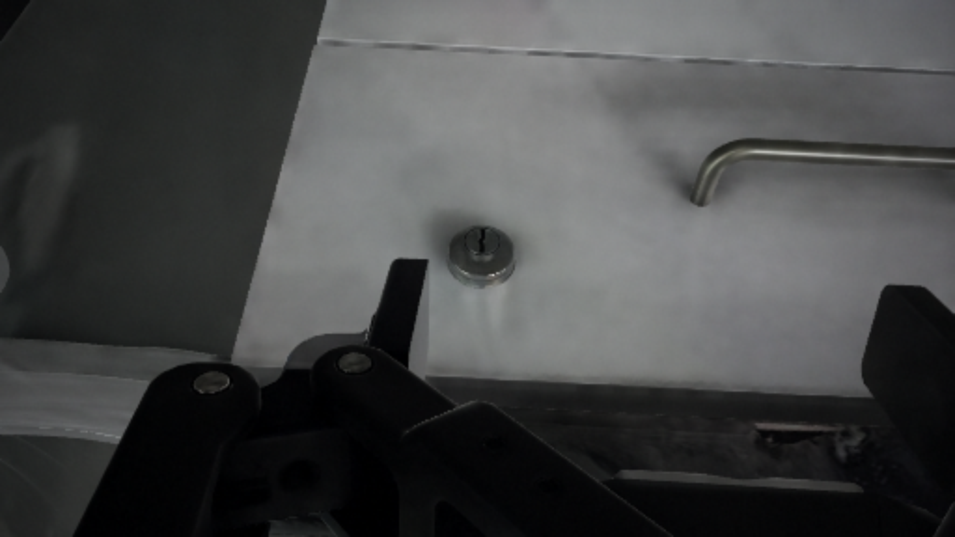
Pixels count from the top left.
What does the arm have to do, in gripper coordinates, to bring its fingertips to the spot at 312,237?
left by 9.4 cm, down by 3.3 cm and forward by 10.1 cm

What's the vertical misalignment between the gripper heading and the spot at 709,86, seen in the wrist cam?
up by 0.3 cm

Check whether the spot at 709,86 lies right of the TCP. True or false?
true

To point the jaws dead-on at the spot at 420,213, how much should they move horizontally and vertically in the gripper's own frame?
left by 5.8 cm and down by 2.8 cm

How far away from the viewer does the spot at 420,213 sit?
28.7 cm

